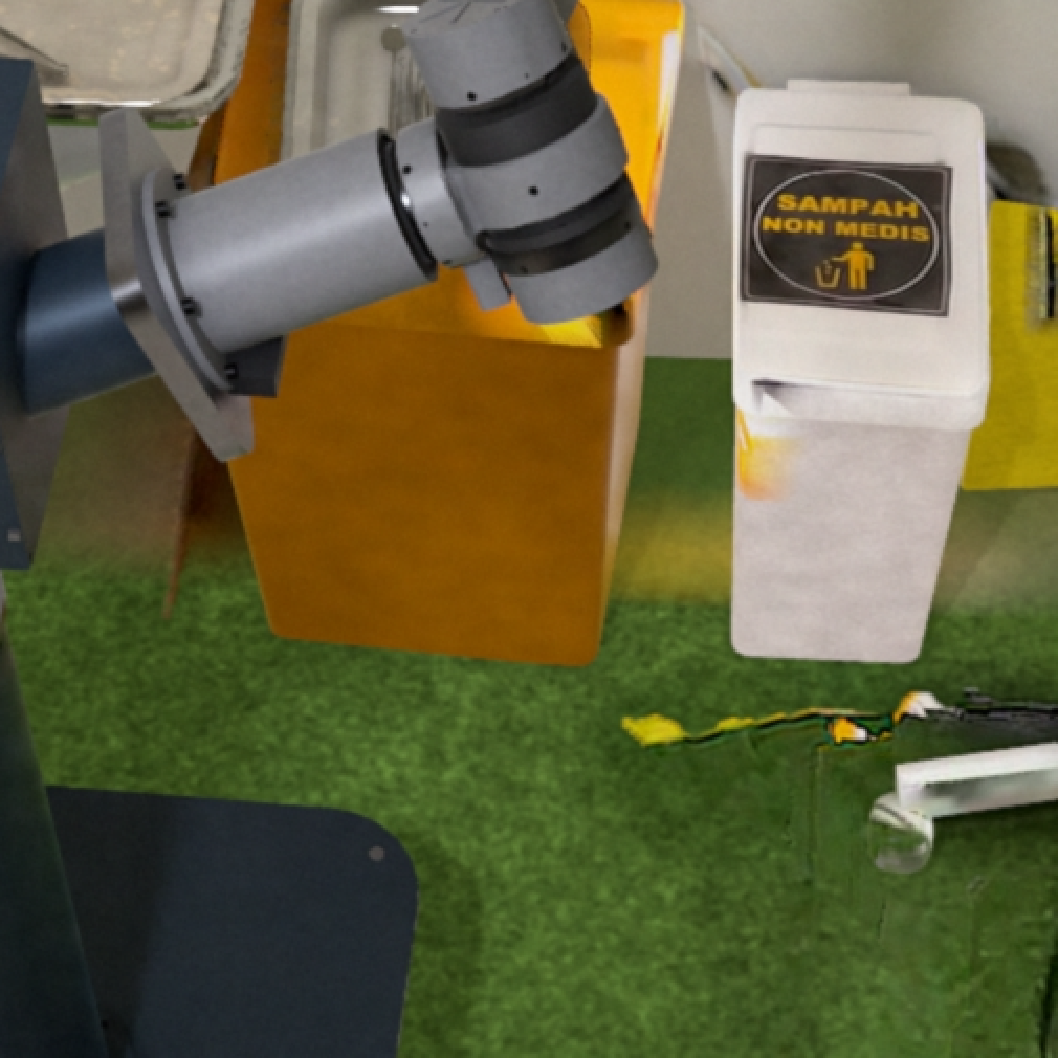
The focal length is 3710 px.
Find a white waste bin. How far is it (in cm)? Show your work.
Position in the image: (845, 162)
Edges: (859, 659), (861, 82)
Size in pixels = sqrt((861 - 859)^2 + (659 - 82)^2) = 577 px
True size: about 47.6 cm
Distance from the camera = focal length * true size / size in pixels = 3710 * 47.6 / 577 = 306.1 cm
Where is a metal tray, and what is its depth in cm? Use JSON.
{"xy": [120, 15], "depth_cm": 237.6}
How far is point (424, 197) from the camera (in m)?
1.809
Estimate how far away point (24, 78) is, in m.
1.845
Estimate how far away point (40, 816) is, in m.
2.261
